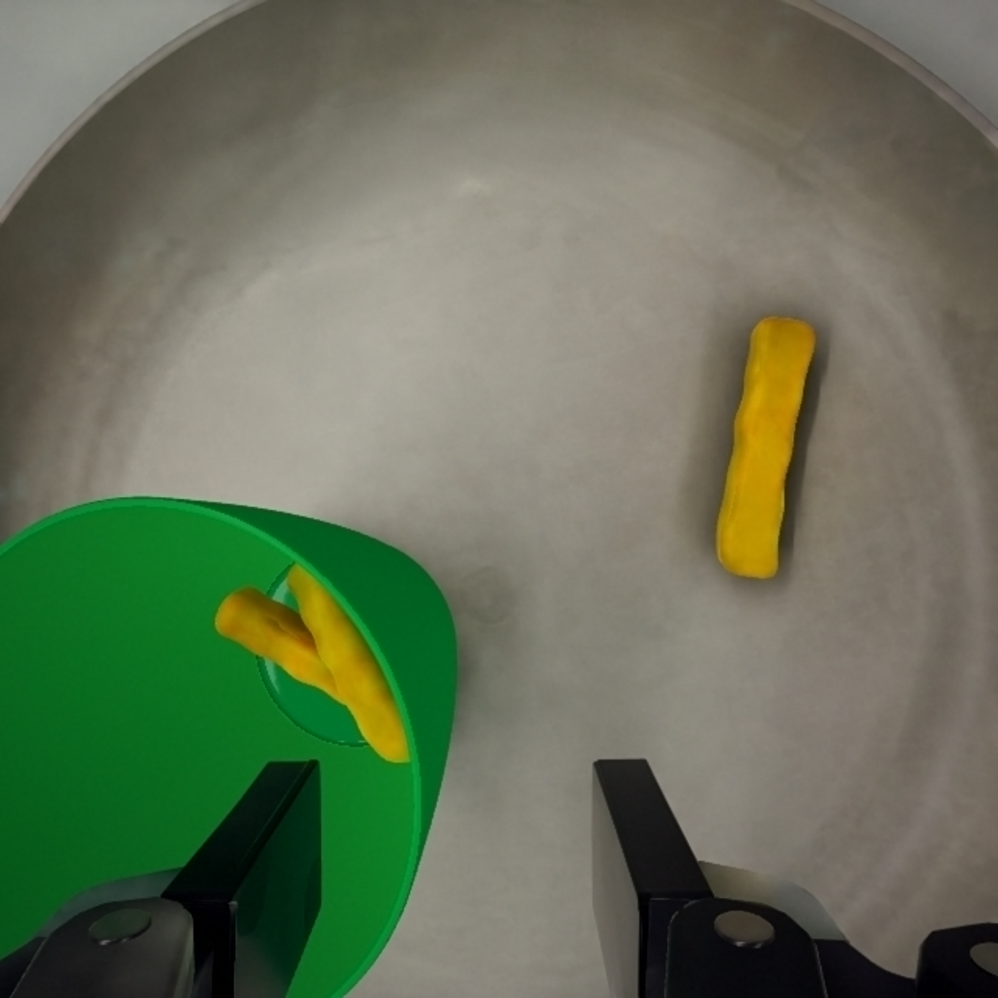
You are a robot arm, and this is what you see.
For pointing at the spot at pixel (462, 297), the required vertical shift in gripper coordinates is up.
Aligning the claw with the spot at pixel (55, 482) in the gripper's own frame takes 10.1 cm left and 4.8 cm up.
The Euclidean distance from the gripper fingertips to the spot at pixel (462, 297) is 11.4 cm.
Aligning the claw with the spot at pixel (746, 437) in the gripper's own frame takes 5.6 cm right and 5.8 cm up.
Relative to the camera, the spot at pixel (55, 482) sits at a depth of 19.1 cm.
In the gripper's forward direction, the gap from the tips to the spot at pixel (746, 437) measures 5.1 cm.
